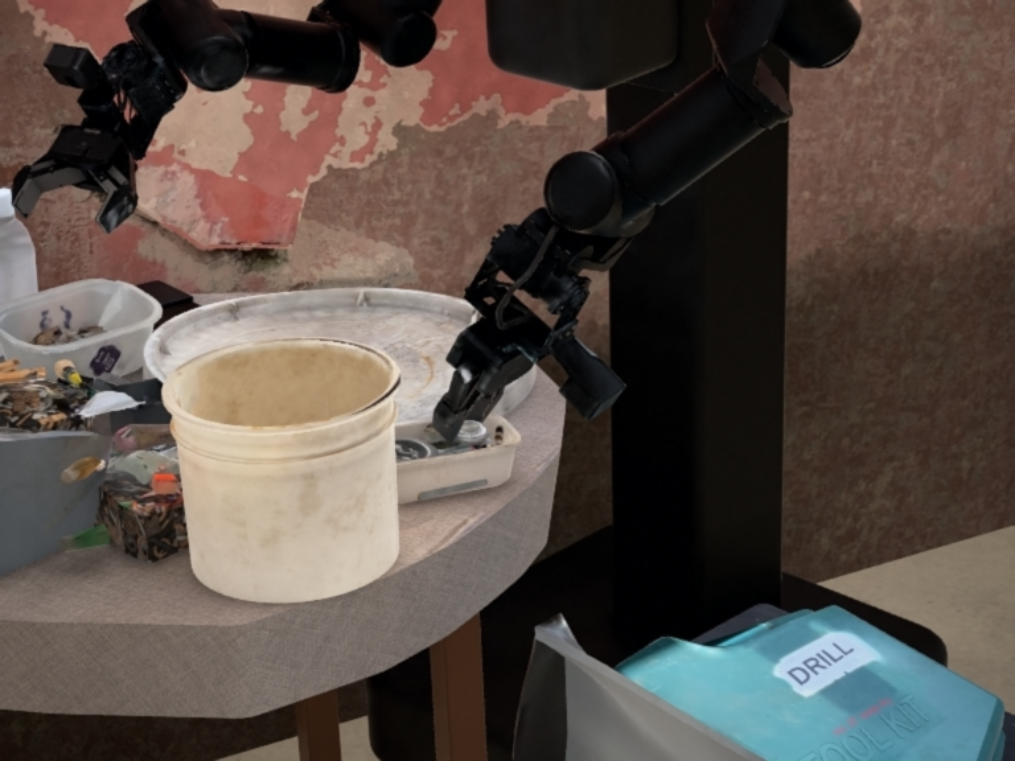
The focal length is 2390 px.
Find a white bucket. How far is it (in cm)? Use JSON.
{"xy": [309, 443], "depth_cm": 214.5}
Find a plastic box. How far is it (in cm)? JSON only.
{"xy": [411, 476], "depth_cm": 237.1}
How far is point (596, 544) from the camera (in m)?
3.36
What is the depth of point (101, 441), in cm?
232.0
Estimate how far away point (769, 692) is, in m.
2.34
